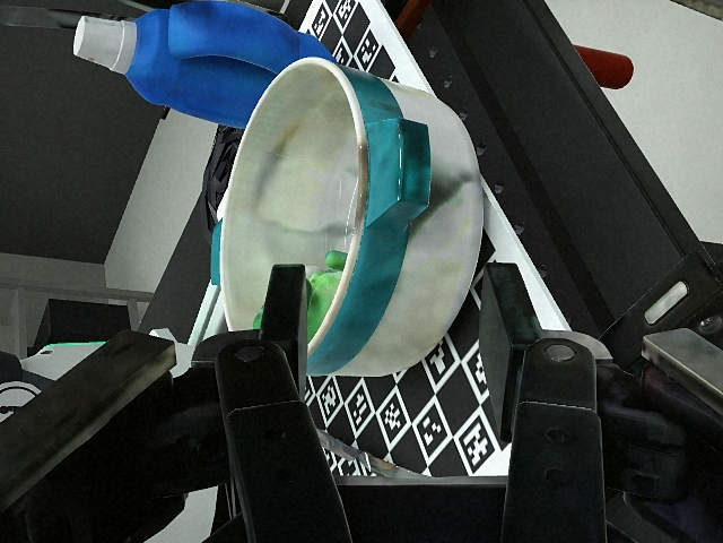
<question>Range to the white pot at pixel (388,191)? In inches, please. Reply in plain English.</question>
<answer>In camera coordinates, the white pot at pixel (388,191) has a depth of 10.7 in.</answer>
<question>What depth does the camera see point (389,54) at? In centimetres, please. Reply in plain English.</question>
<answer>The distance between the lens and point (389,54) is 39.5 cm.</answer>
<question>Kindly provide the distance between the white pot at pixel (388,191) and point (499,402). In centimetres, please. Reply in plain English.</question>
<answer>A string stretched from the white pot at pixel (388,191) to point (499,402) would measure 12.3 cm.</answer>
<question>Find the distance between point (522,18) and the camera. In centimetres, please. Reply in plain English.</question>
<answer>Point (522,18) is at a depth of 40.3 cm.</answer>
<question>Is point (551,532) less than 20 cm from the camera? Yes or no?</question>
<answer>Yes.</answer>
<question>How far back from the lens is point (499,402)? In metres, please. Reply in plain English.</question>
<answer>The camera sees point (499,402) at a depth of 0.161 m.</answer>
